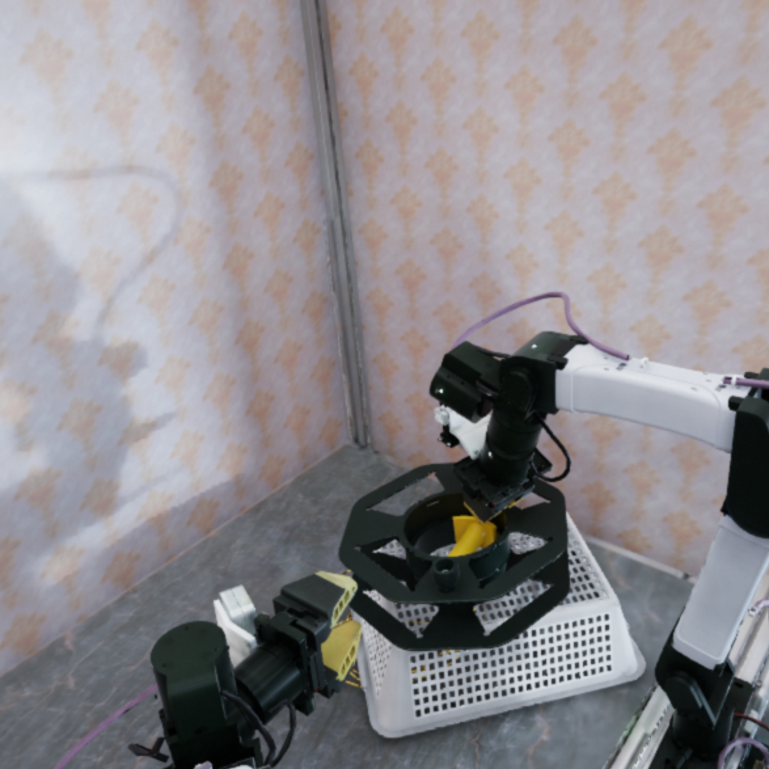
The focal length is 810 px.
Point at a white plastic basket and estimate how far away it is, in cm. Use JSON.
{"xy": [393, 714], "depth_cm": 93.6}
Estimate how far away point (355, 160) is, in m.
1.304
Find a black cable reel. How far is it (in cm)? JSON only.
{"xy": [434, 528], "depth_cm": 99.3}
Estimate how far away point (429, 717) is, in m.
0.948
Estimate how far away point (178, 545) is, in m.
1.240
